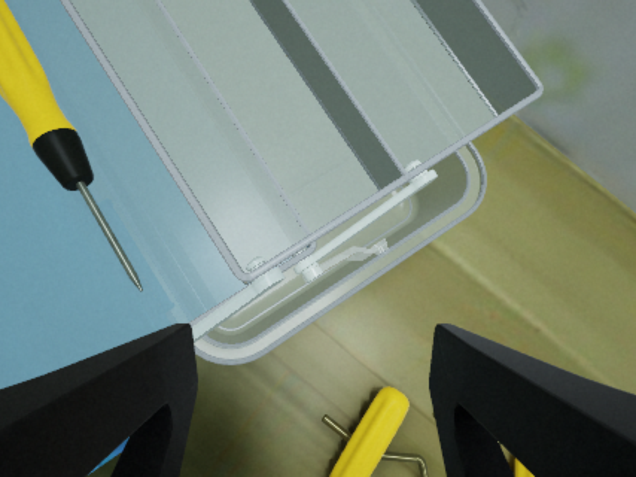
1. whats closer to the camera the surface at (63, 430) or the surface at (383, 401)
The surface at (63, 430), by the look of it.
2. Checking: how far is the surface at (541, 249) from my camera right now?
Somewhere near 286 millimeters.
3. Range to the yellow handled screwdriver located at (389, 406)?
Around 224 millimeters.
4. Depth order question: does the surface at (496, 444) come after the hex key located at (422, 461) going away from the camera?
no
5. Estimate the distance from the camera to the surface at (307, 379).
I'd estimate 242 millimeters.
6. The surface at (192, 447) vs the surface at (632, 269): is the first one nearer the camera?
yes
